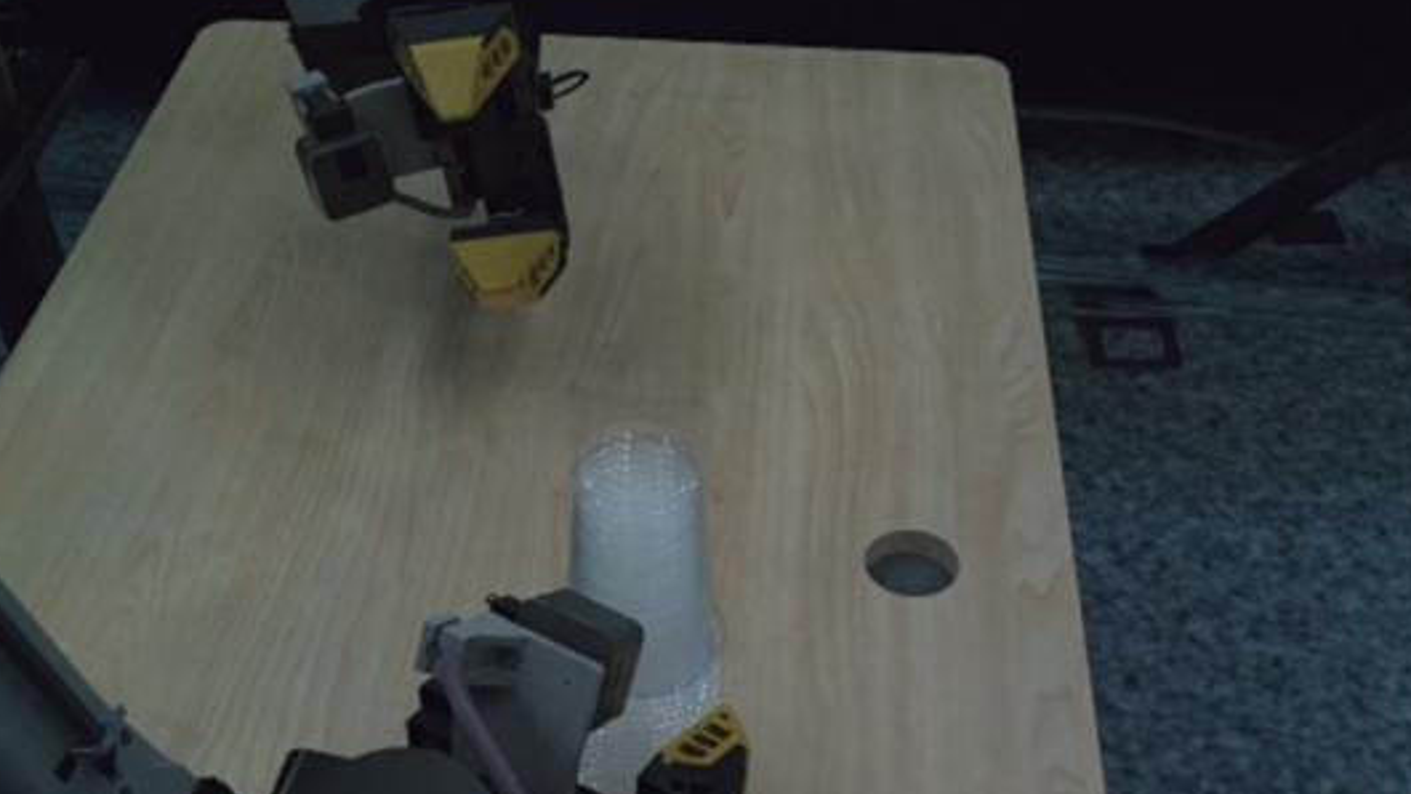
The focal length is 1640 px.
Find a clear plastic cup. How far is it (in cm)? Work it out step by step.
Position in the image: (656, 568)
Opposite edges: (635, 421), (669, 692)
Apparent size = sqrt((669 - 635)^2 + (692 - 421)^2) = 273 px
True size ≈ 10.9 cm
Distance from the camera = focal length * true size / apparent size = 1640 * 10.9 / 273 = 65.5 cm
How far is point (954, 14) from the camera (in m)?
2.080
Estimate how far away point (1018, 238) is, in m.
1.061
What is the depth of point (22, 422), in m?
0.895
